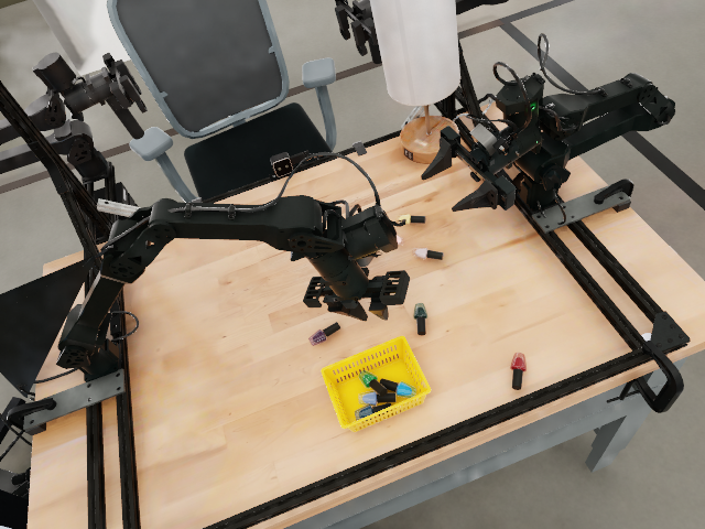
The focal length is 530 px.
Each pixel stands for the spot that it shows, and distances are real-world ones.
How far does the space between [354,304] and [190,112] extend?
137.2 centimetres

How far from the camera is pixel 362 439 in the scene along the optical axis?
2.813 ft

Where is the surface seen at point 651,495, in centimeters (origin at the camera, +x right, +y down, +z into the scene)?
(83.8, 64.6, 148.2)

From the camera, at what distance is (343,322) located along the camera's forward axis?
1.001 m

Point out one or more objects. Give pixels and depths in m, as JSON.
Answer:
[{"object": "yellow plastic basket", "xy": [339, 393], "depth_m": 0.908}]

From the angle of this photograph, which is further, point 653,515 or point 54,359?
point 653,515

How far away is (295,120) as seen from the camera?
1975mm

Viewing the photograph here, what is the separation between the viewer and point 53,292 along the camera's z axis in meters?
0.783

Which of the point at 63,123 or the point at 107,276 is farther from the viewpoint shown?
the point at 63,123

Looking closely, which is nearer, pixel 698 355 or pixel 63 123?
pixel 63 123

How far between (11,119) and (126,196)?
429mm

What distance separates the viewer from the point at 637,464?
1.536 m

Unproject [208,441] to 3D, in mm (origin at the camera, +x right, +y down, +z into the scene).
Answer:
(-244, 301, 899)

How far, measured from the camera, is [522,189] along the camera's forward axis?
1.051 meters

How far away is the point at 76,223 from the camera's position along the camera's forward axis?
1.071 meters

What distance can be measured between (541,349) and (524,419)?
0.415 feet

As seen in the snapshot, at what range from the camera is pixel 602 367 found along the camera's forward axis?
2.768ft

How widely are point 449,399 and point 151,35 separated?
1.526 metres
